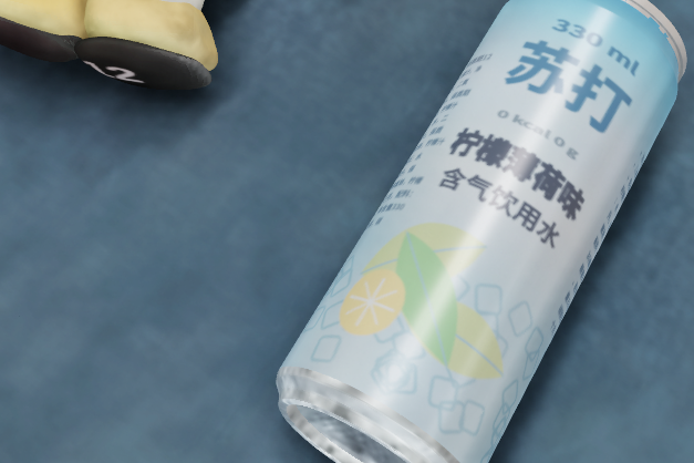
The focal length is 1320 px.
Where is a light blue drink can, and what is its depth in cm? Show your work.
Location: (456, 232)
Opposite edges: (399, 174), (579, 285)
Size in the image = sqrt((579 - 399)^2 + (285 - 174)^2) = 211 px
True size ≈ 5.5 cm
Depth = focal length * true size / size in the image = 1320 * 5.5 / 211 = 34.4 cm
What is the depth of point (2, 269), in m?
0.372
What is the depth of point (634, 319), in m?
0.385
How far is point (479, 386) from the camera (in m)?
0.319
